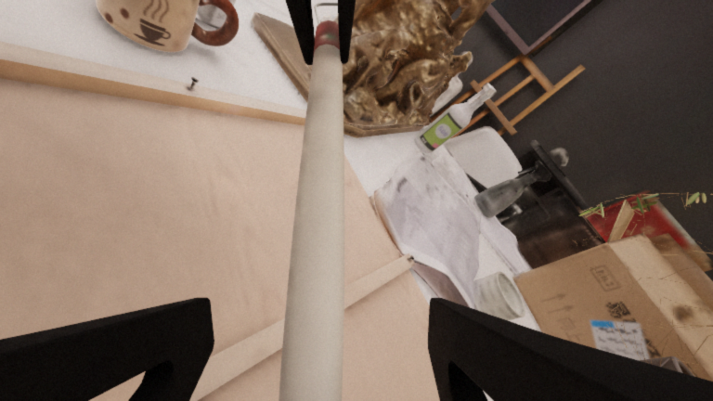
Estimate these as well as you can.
closer: the white sheet at (509, 246) or the spot at pixel (419, 267): the spot at pixel (419, 267)
the green white bottle at (441, 134) z distance from camera: 71.3 centimetres
depth to the grey spray bottle at (488, 200): 79.0 centimetres
the spot at pixel (387, 369) camera depth: 28.8 centimetres
which farther the spot at pixel (179, 107) or the spot at pixel (194, 274): the spot at pixel (179, 107)
viewer distance to the spot at pixel (536, 273): 65.8 centimetres
the spot at pixel (213, 102) depth estimate: 31.1 centimetres
depth of the spot at pixel (113, 164): 22.1 centimetres
